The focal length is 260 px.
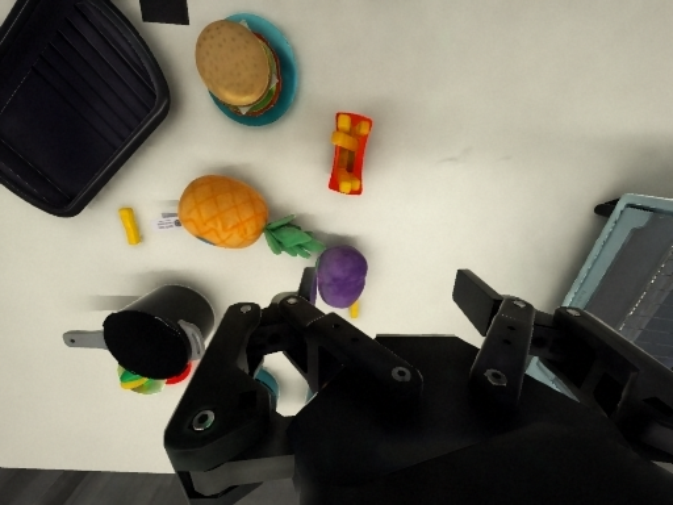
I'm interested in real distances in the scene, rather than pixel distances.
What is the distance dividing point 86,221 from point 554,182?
0.635 meters

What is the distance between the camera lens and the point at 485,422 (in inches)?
2.52

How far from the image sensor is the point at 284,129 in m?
0.312

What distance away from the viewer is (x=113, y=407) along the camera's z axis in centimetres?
50.0

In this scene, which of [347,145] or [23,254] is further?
[23,254]

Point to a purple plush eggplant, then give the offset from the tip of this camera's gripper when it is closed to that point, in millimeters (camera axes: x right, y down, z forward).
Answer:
(342, 288), offset (-22, 31, 152)

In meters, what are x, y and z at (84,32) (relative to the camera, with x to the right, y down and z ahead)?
(-0.273, -0.239, 0.278)

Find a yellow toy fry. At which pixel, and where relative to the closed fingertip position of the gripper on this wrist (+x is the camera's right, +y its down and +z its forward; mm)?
[129,213], offset (-309, -66, 175)

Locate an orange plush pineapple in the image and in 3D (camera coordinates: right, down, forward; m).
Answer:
(234, 203), at (-0.110, -0.053, 0.277)

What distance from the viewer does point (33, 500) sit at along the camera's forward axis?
2.233 ft

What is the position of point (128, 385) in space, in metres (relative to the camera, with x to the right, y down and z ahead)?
(-0.331, 0.212, 0.407)

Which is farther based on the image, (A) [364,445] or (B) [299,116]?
(B) [299,116]

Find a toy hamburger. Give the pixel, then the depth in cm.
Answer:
[224,59], 22.8 cm

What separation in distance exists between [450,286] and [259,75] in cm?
36.0

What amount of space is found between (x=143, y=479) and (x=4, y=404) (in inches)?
16.12

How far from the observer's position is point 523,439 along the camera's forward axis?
3.8cm

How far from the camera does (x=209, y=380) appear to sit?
72 mm

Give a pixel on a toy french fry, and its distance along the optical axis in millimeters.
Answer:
[352, 144], 276 millimeters

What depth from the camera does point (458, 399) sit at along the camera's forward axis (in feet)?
0.230

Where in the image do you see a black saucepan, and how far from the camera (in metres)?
(139, 332), 0.386 metres

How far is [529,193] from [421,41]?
0.753ft

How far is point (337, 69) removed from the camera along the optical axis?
289 mm

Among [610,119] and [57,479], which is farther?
[57,479]
